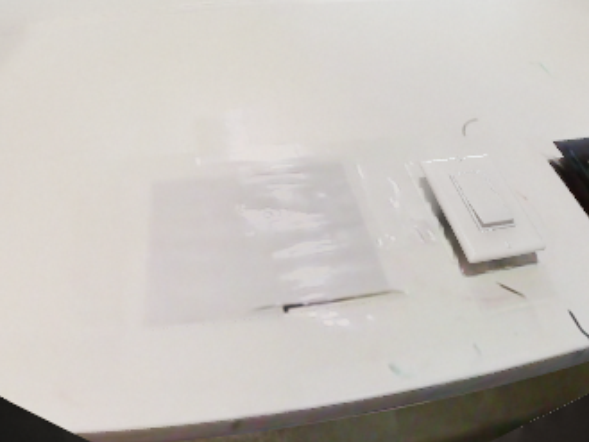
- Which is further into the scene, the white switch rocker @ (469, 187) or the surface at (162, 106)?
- The surface at (162, 106)
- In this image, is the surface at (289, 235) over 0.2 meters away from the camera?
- Yes
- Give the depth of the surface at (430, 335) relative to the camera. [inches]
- Roughly 15.5 inches
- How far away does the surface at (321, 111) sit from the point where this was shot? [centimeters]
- Roughly 57.1 centimeters
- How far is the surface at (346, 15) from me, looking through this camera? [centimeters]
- Roughly 72.5 centimeters
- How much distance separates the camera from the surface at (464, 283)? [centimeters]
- Roughly 42.5 centimeters
